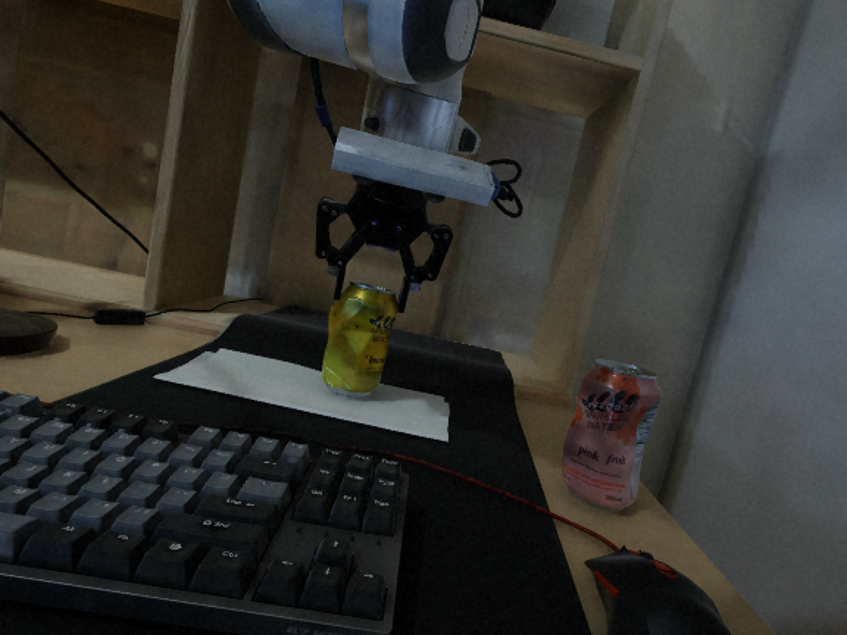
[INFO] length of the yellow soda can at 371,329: 5 inches.
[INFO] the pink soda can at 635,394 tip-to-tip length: 5 inches.
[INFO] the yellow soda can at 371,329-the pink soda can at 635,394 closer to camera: The pink soda can.
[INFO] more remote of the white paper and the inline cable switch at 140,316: The inline cable switch.
